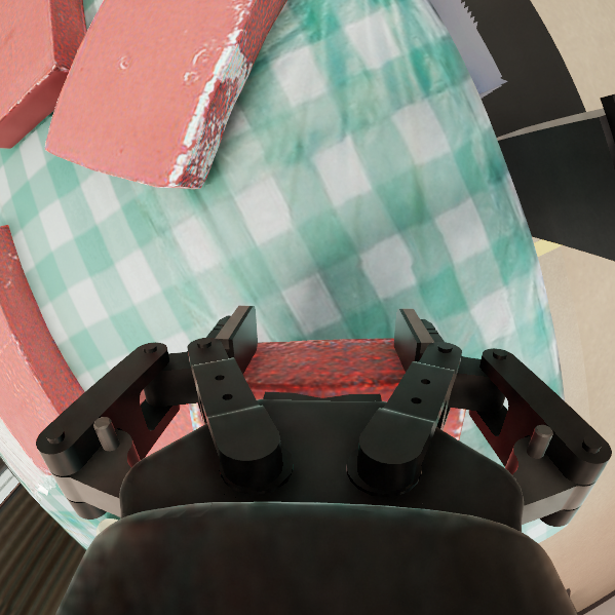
<question>How far forward until the jaws are level with the red brick near <16, 79>? Round it.</question>
<answer>4 centimeters</answer>
<question>Could you tell me how far to the left or right the red brick near <16, 79> is from the fingers? Round it.</question>
<answer>23 centimeters left</answer>
<question>What's the gripper-frame vertical offset between the gripper's line and the red brick near <16, 79>? Round it.</question>
<answer>17 centimeters up</answer>
